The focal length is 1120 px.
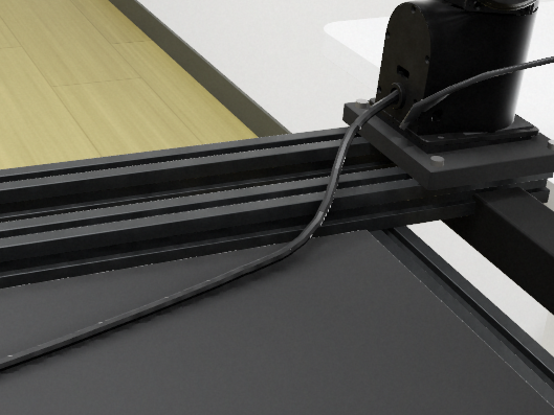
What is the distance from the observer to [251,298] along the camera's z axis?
0.651 metres

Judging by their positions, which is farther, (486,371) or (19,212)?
(19,212)

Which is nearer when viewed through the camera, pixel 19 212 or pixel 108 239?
pixel 108 239

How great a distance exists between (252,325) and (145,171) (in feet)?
0.530

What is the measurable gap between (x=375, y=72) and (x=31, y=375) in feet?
1.783

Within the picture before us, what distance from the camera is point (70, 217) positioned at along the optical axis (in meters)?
0.673

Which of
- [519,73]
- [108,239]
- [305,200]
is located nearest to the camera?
[108,239]

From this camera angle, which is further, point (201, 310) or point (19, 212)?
point (19, 212)

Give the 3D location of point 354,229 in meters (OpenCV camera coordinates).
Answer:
(0.051, 0.014, 0.740)

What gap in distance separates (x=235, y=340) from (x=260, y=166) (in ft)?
0.631

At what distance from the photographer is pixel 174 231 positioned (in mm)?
681

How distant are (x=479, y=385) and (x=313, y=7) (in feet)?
6.184

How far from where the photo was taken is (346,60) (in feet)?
3.504

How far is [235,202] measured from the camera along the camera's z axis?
71.4 centimetres

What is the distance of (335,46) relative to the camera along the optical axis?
108.3 cm

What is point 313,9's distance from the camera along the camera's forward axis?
94.63 inches

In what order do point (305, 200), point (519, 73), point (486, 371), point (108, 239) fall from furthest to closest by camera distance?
1. point (519, 73)
2. point (305, 200)
3. point (108, 239)
4. point (486, 371)

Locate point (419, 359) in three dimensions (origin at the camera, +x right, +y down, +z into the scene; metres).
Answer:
(0.077, 0.082, 0.608)

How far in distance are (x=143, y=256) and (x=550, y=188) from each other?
31.8 cm

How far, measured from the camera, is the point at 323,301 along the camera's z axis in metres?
0.653

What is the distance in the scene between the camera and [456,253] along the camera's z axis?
2047 mm

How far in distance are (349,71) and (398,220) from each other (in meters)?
0.342

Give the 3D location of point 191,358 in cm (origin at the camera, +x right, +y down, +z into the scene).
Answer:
(-4.6, 8.0, 59.3)
